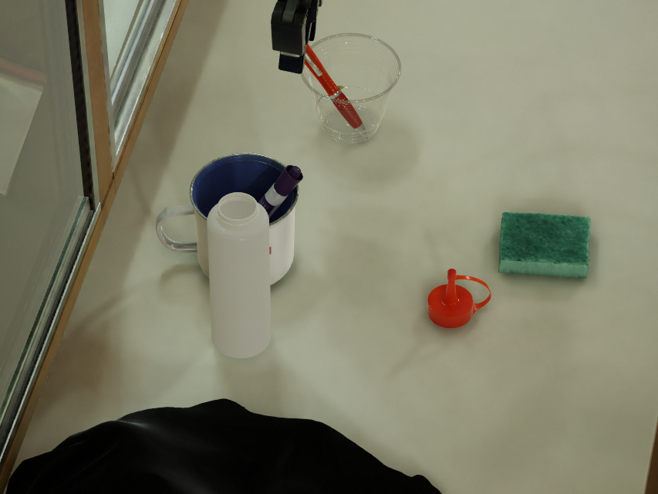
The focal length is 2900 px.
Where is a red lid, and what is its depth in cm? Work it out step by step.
Position in the image: (441, 300)
Opposite edges: (436, 324), (475, 278)
Size in pixels = √((475 - 436)² + (324 - 278)²) = 60 px
True size ≈ 5.5 cm
Distance from the camera = focal length × true size / size in pixels = 2900 × 5.5 / 60 = 265.8 cm
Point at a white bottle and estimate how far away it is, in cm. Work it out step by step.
Position in the image: (232, 316)
Opposite edges: (209, 275), (269, 274)
Size in pixels = √((269 - 209)² + (275 - 274)²) = 60 px
True size ≈ 5.2 cm
Distance from the camera = focal length × true size / size in pixels = 2900 × 5.2 / 60 = 251.3 cm
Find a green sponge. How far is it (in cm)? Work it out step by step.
Position in the image: (547, 256)
Opposite edges: (499, 241), (588, 247)
Size in pixels = √((588 - 499)² + (247 - 241)²) = 89 px
True size ≈ 8.0 cm
Distance from the camera = focal length × true size / size in pixels = 2900 × 8.0 / 89 = 260.7 cm
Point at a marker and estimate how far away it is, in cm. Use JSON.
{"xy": [273, 203], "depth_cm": 258.7}
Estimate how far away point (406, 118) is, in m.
2.778
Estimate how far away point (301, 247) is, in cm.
266.0
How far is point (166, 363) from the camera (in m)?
2.561
